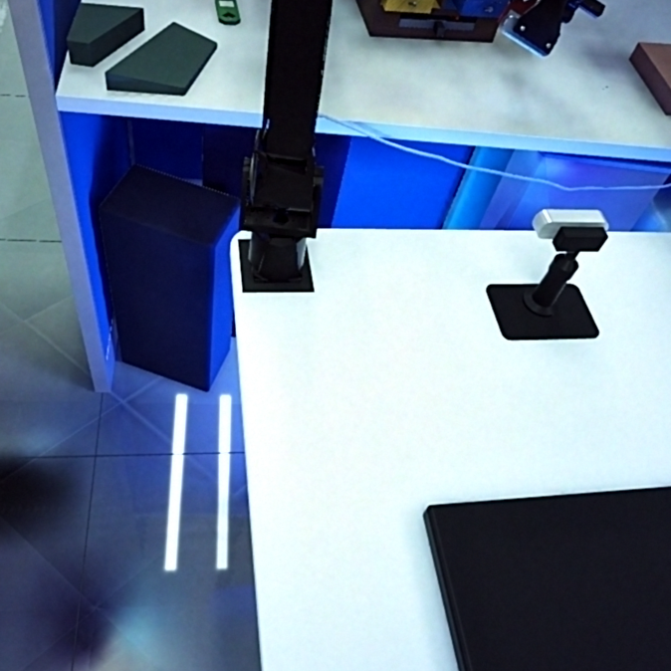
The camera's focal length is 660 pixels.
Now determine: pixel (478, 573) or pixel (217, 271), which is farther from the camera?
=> Pixel (217, 271) is further.
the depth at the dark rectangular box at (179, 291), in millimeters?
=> The depth is 1226 millimetres.
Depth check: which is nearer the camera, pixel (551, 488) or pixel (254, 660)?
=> Pixel (551, 488), it seems.
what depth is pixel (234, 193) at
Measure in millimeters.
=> That's 1217 millimetres.
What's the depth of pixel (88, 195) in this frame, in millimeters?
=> Close to 1116 millimetres.
